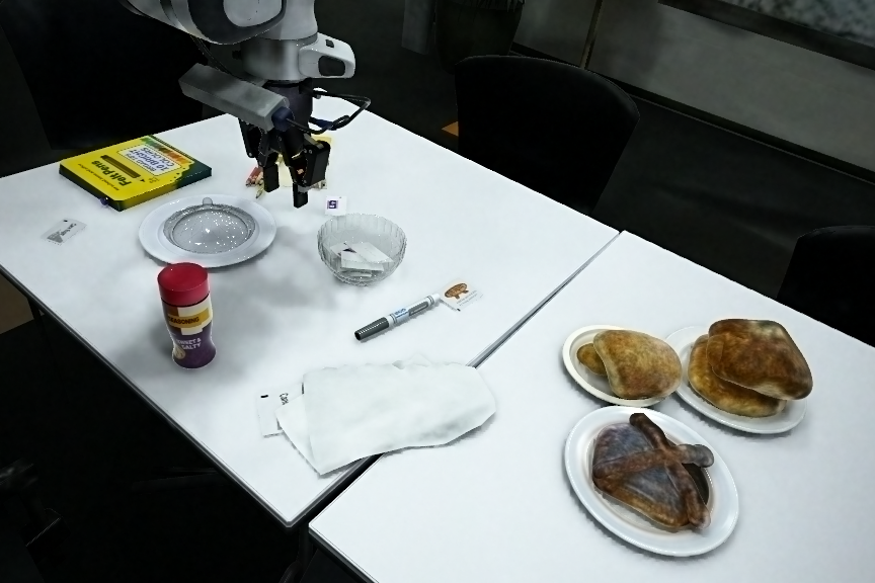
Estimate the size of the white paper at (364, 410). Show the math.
Actual size ≈ 24.2 cm
Opposite edges: (283, 431), (483, 380)
Apparent size = √((483 − 283)² + (431 − 380)²) = 206 px
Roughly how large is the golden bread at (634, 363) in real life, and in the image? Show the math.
Actual size ≈ 9.2 cm
Opposite edges: (604, 365), (680, 361)
Apparent size = √((680 − 604)² + (365 − 361)²) = 76 px
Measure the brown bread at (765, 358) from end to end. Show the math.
Actual size ≈ 11.7 cm
Opposite edges: (706, 352), (807, 363)
Apparent size = √((807 − 706)² + (363 − 352)²) = 102 px
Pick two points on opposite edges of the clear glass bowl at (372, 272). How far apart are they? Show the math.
Actual size ≈ 11.9 cm
Opposite edges: (317, 249), (404, 249)
Apparent size = 404 − 317 = 87 px
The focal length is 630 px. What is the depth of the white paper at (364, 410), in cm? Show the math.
Distance from the camera = focal length × actual size / apparent size = 630 × 24.2 / 206 = 74.0 cm
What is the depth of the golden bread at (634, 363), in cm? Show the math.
Distance from the camera = focal length × actual size / apparent size = 630 × 9.2 / 76 = 76.3 cm
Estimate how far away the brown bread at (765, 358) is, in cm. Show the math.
Distance from the camera = focal length × actual size / apparent size = 630 × 11.7 / 102 = 72.3 cm
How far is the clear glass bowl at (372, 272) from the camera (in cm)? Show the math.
Distance from the camera = focal length × actual size / apparent size = 630 × 11.9 / 87 = 86.2 cm
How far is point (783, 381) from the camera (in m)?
0.744
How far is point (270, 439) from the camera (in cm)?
67.0
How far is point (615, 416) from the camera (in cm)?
75.0
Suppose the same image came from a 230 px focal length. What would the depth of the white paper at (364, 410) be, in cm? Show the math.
Distance from the camera = focal length × actual size / apparent size = 230 × 24.2 / 206 = 27.0 cm
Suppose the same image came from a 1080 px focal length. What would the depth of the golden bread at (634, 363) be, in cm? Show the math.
Distance from the camera = focal length × actual size / apparent size = 1080 × 9.2 / 76 = 130.7 cm
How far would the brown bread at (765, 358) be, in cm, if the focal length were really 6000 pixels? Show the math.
Distance from the camera = focal length × actual size / apparent size = 6000 × 11.7 / 102 = 688.2 cm
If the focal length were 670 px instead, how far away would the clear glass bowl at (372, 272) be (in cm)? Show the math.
Distance from the camera = focal length × actual size / apparent size = 670 × 11.9 / 87 = 91.6 cm
